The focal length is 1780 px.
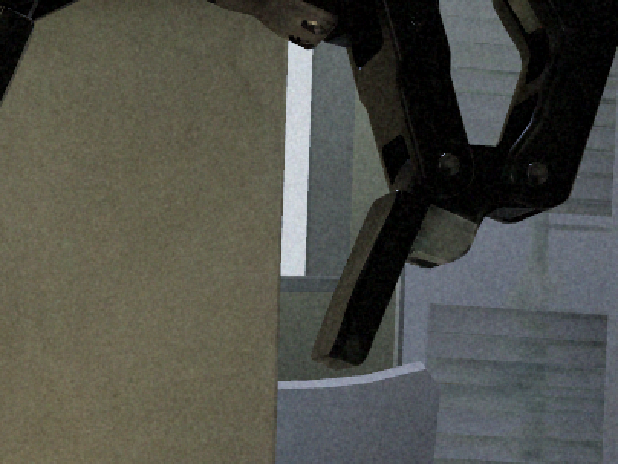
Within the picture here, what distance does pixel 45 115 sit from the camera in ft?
2.58

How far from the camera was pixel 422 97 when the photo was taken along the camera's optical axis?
1.192 feet

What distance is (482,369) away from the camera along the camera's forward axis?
2.33 metres

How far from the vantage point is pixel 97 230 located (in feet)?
2.62

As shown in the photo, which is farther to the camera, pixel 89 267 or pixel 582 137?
pixel 89 267

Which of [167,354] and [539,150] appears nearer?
[539,150]

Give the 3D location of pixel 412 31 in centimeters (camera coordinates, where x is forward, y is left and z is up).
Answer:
(36.0, -2.1, 4.1)

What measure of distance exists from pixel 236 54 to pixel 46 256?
5.02 inches

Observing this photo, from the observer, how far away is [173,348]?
0.81m

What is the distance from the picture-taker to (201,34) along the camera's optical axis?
2.658ft

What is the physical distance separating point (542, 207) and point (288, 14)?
6.6 cm

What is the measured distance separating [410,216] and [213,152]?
18.08 inches

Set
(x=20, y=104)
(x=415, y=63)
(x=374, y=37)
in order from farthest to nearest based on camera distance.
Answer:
(x=20, y=104) > (x=374, y=37) > (x=415, y=63)

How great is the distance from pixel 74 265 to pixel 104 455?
0.09 m

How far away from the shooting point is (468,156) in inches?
14.33

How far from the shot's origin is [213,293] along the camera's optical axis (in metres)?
0.82

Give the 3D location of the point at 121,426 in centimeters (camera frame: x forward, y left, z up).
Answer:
(80.9, 8.6, -8.9)

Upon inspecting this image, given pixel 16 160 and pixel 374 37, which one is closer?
pixel 374 37

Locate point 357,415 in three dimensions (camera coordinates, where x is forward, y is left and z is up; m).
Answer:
(1.827, -0.049, -0.189)

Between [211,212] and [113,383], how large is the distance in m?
0.09

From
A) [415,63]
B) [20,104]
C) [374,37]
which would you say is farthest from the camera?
[20,104]

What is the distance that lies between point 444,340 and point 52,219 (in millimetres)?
1570

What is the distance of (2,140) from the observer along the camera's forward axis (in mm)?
781
